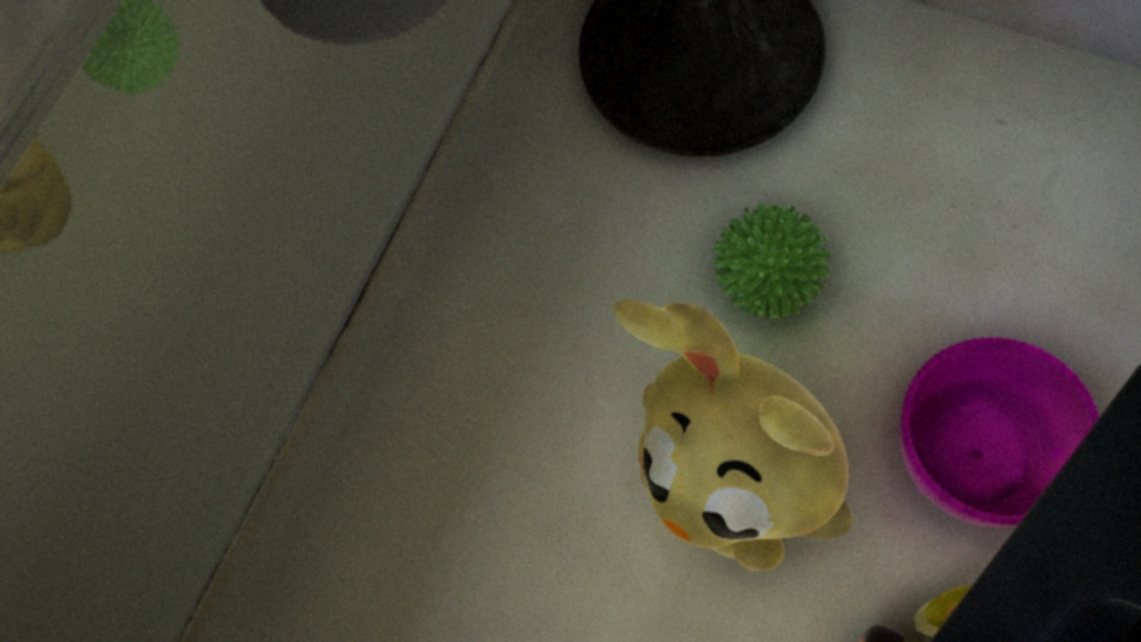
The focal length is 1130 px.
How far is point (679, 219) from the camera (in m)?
0.42
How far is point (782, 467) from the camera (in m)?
0.29
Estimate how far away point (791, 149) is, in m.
0.43
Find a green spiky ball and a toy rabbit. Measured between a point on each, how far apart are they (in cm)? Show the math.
Green spiky ball: pixel (753, 268), depth: about 37.7 cm
Toy rabbit: pixel (785, 458), depth: about 28.7 cm
Gap across the image: about 5.3 cm
Depth gap = 37.7 - 28.7 = 9.0 cm
Straight-line distance = sqrt(gap across the image^2 + depth gap^2) = sqrt(5.3^2 + 9.0^2) = 10.4 cm
